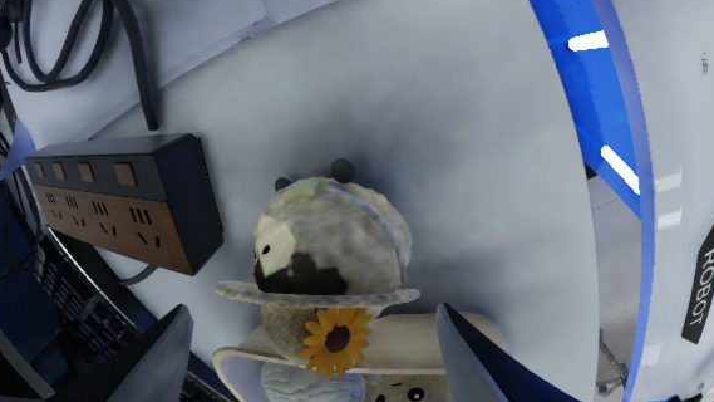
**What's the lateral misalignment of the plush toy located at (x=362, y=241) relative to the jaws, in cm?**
right 1.8

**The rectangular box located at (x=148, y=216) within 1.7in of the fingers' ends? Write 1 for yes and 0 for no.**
0

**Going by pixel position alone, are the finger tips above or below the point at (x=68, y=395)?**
above

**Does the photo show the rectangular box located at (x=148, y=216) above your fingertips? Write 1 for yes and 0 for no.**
1

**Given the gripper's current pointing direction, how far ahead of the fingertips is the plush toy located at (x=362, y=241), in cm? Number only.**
1.0

